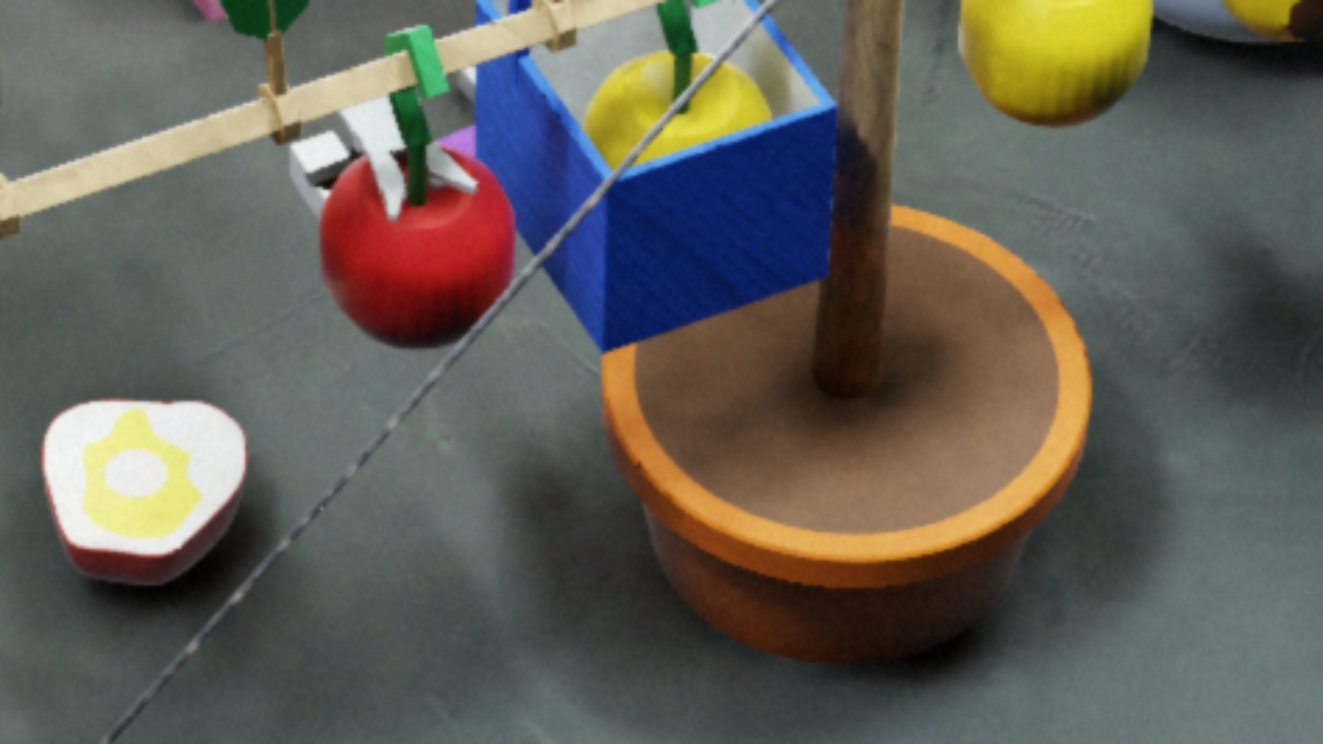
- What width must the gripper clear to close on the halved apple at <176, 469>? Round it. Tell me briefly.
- For the halved apple at <176, 469>, the width is 5 cm.
